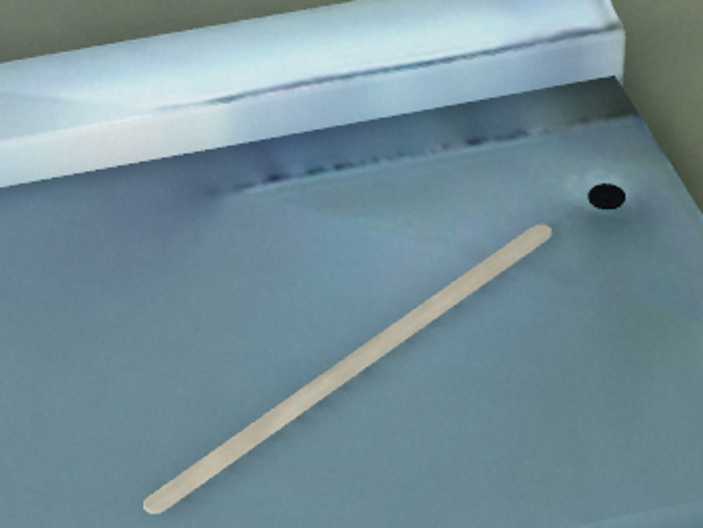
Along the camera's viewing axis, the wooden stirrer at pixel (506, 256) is 1097 mm out.
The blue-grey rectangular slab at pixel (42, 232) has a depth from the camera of 1106 mm.
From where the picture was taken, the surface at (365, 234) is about 1106 mm away.
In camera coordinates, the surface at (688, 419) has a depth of 1055 mm.
